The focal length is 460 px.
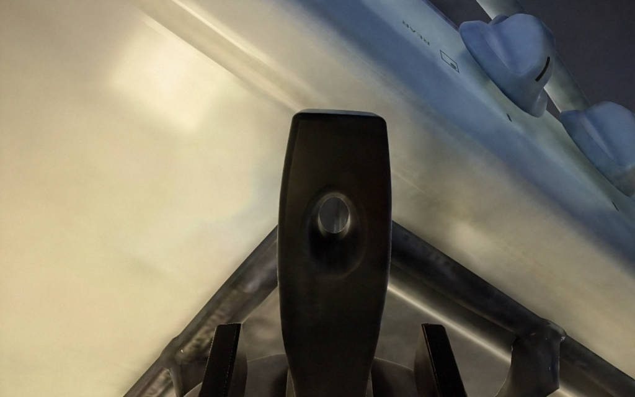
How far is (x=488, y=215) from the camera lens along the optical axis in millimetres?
174

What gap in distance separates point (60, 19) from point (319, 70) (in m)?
0.08

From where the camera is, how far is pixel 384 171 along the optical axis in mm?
80

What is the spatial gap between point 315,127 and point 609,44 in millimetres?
1207

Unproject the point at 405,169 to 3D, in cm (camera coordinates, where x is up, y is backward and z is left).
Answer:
(1.0, -16.4, -3.1)

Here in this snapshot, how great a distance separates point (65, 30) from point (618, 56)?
3.977ft

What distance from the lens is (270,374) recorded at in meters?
0.17

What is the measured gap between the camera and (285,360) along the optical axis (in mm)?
173

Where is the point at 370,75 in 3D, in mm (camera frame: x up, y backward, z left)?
(39, -146, -17)

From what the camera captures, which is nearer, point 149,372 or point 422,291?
point 422,291

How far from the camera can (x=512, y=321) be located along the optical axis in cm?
20.7

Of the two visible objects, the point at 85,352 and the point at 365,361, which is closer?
the point at 365,361

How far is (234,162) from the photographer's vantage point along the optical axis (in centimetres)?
16.8

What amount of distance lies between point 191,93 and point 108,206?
0.197 feet

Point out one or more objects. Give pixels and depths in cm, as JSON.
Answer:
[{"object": "stove knob", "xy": [511, 41], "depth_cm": 21.1}, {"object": "burner grate", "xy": [540, 379], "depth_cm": 19.9}]

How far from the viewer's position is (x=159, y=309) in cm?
20.9

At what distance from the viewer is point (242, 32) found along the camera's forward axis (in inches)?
5.47

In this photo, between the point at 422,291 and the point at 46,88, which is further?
the point at 422,291
